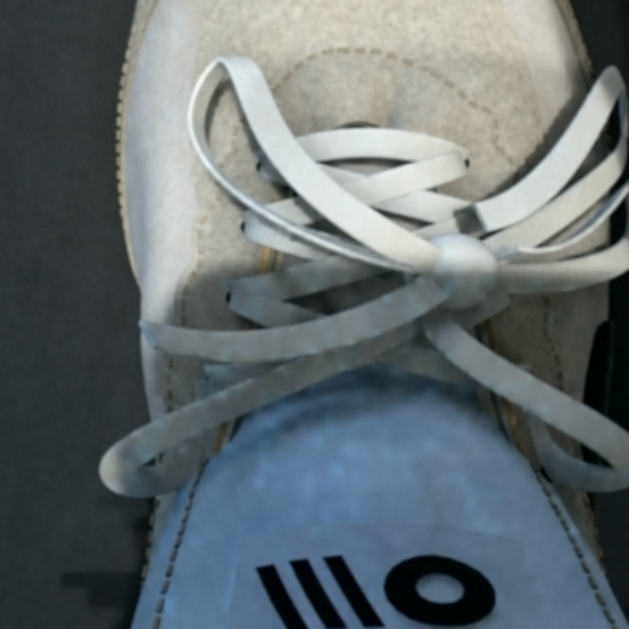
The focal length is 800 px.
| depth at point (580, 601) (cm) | 11 |
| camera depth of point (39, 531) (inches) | 10 |
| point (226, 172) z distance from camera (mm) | 161 |
